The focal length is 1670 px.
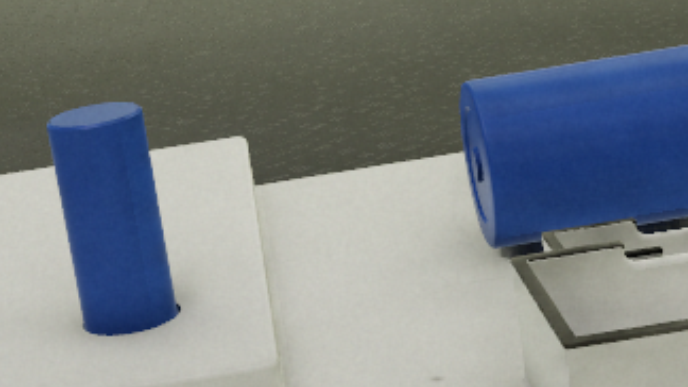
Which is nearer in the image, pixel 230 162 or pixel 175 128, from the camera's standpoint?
pixel 230 162

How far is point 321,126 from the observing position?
48.0 centimetres

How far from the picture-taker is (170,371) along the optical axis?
0.257 m

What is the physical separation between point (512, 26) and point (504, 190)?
0.268 m

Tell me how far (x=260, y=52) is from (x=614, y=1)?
0.127m

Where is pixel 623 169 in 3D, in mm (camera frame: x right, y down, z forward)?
(52, -5, 320)

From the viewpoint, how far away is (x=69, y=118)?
27.4 centimetres

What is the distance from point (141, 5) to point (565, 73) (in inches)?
17.78

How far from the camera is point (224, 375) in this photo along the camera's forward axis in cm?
25.5

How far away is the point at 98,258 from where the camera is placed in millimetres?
273

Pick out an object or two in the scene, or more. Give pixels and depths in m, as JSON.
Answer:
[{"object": "blue upright peg", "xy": [119, 268], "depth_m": 0.273}, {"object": "large blue cylinder", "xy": [542, 175], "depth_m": 0.318}]

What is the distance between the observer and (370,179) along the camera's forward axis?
396mm

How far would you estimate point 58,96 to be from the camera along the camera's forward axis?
578 mm

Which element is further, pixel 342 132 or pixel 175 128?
pixel 175 128

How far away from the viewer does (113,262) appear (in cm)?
27.3

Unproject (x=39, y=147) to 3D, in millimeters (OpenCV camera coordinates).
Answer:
(-93, -14, 507)

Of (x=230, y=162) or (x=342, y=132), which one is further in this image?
(x=342, y=132)

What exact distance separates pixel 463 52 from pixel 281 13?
14.2 centimetres
